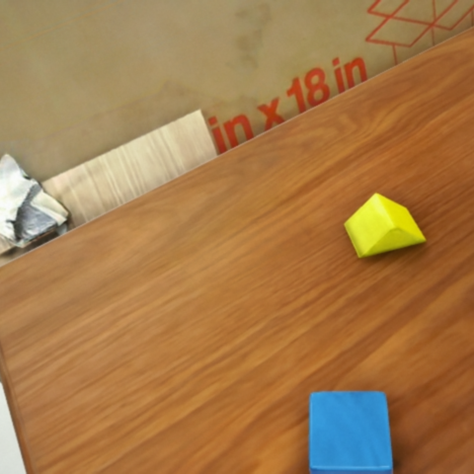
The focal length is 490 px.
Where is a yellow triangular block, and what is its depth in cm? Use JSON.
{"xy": [394, 222], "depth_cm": 26.9}
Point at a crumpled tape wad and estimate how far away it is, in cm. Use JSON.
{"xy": [32, 208], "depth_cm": 33.4}
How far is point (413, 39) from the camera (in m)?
0.453
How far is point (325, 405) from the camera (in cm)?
19.1
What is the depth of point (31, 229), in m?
0.335
